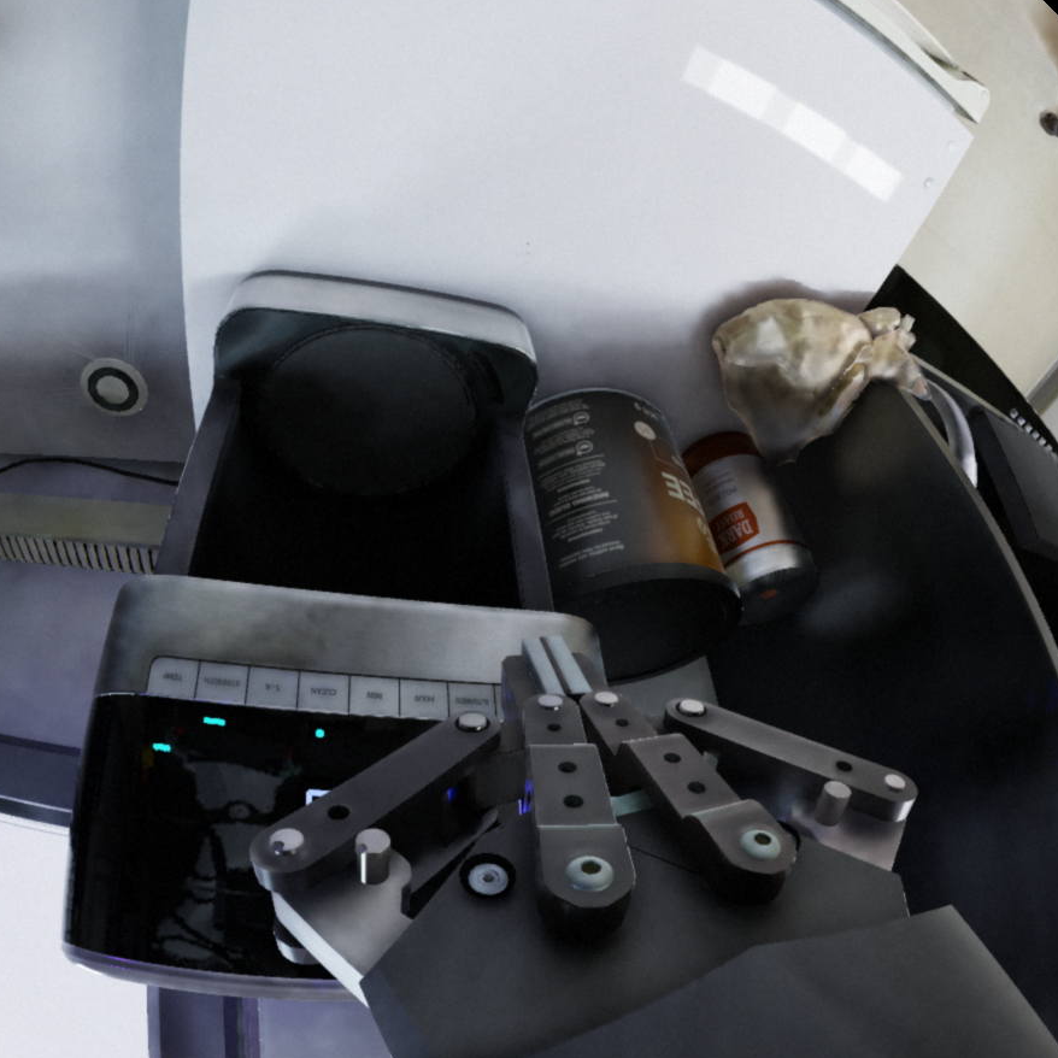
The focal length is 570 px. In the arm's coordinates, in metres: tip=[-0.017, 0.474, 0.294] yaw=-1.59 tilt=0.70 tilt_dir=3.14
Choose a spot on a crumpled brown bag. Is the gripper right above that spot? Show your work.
Crumpled brown bag: pixel (769, 375)
Going straight down, the gripper lands at: (473, 258)
Error right in the image ≈ 0.202 m
Error up in the image ≈ -0.042 m
Image right, in the arm's axes = (cos(yaw), sin(yaw)) = (cos(-1.59), sin(-1.59)) = (-0.019, -1.000)
Image up, in the arm's axes = (-sin(yaw), cos(yaw)) = (1.000, -0.019)
Move = error right × image right + error up × image up = 0.202 × (-0.019, -1.000) + (-0.042) × (1.000, -0.019) = (-0.046, -0.201) m
Target = tip + move = (-0.017, 0.474) + (-0.046, -0.201) = (-0.063, 0.273) m
Distance to move = √((-0.046)² + (-0.201)²) = 0.206 m
Lined up (within 0.02 m)? 0.206 ≥ 0.02, so no
